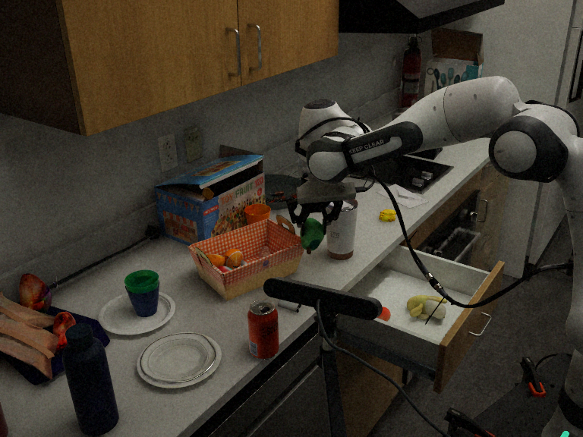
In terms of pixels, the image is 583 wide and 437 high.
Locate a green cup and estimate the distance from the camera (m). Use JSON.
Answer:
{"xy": [138, 281], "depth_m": 1.392}

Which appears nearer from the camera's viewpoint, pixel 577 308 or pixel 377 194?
pixel 577 308

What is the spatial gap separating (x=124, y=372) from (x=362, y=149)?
0.68 metres

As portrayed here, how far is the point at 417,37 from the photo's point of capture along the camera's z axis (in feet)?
9.43

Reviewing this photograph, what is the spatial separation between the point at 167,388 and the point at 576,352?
2.583ft

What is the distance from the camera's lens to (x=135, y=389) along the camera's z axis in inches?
45.75

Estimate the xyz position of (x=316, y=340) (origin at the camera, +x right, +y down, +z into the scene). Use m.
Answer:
(0.064, 0.305, 1.419)

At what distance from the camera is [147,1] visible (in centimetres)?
109.2

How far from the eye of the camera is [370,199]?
1.96 metres

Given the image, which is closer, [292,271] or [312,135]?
[312,135]

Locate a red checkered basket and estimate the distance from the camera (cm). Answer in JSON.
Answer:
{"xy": [278, 242], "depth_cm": 158.7}

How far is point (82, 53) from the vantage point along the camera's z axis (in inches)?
39.62

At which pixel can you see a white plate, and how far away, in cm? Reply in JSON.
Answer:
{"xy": [114, 315], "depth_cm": 138.2}

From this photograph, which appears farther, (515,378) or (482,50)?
(482,50)

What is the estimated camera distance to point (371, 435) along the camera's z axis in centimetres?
213.7

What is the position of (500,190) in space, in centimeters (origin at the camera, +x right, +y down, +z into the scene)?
(100.6, -13.7, 272.6)

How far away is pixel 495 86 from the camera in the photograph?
0.98 meters

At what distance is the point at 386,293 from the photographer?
1736mm

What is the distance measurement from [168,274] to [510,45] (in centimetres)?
197.9

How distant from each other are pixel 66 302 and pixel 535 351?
6.686 feet
